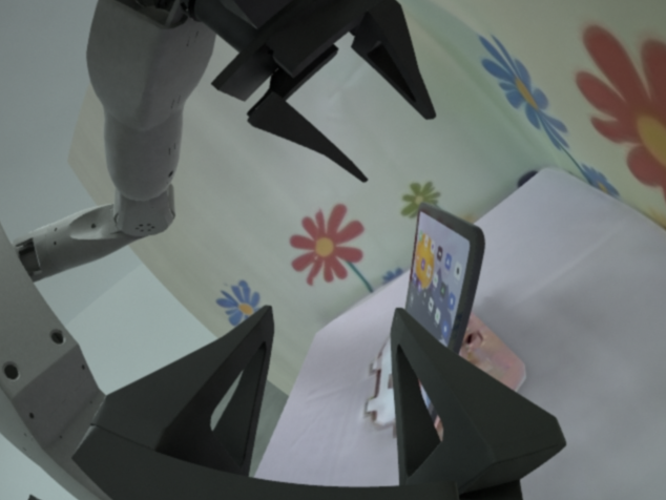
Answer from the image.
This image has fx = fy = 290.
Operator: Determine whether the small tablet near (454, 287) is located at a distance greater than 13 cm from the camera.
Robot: yes
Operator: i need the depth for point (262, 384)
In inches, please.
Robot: approx. 3.9 in
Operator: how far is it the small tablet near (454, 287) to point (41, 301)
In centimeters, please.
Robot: approx. 61.9 cm
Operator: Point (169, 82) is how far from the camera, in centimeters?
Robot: approx. 18.2 cm
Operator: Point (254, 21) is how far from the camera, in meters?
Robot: approx. 0.069 m
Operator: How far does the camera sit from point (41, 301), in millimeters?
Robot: approx. 317 mm
